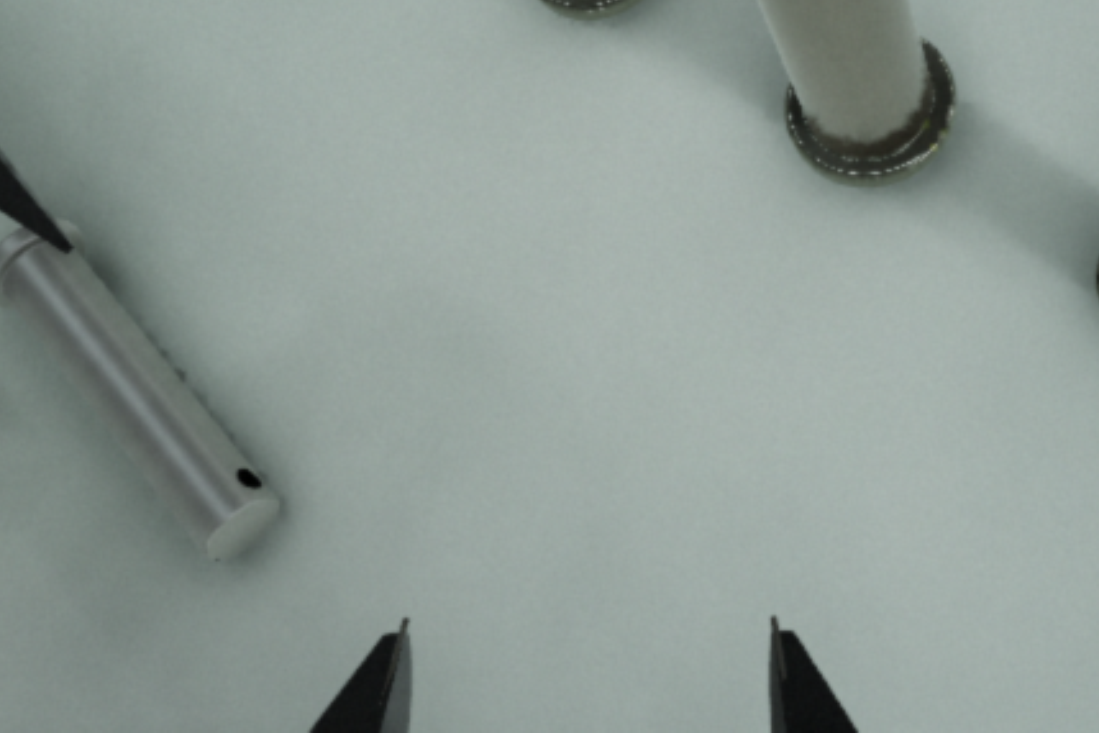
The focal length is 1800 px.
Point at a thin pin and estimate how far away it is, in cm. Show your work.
Position in the image: (139, 385)
Edge pixels: (10, 233), (246, 548)
Apparent span = √((246 − 10)² + (548 − 233)²) = 394 px
Real span ≈ 6.5 cm
Distance from the camera = focal length × real span / apparent span = 1800 × 6.5 / 394 = 29.7 cm
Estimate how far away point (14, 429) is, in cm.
30.2
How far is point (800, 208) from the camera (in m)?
0.278
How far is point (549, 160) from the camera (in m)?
0.292
